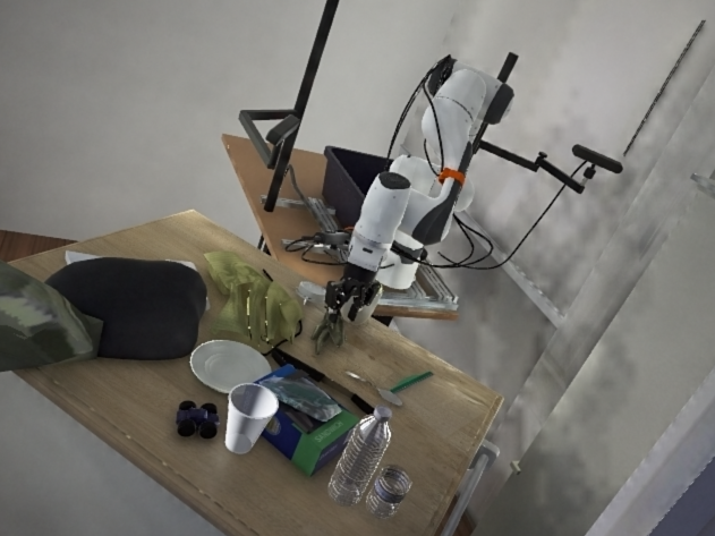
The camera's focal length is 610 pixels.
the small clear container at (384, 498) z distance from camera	3.4 ft
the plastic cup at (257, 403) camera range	3.6 ft
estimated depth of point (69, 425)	3.8 ft
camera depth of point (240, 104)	10.1 ft
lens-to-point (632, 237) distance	6.2 ft
